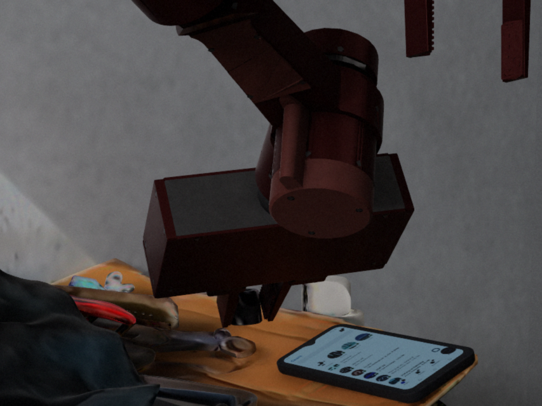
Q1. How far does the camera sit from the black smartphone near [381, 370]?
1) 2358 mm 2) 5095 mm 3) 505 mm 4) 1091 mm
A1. 4)

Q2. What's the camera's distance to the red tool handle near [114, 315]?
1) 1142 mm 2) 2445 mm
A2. 1)

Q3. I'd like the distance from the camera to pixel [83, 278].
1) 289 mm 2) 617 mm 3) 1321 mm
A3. 3)

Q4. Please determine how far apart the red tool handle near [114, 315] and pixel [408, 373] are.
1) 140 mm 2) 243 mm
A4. 2)

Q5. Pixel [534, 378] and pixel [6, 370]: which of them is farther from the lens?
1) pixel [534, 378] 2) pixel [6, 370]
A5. 1)

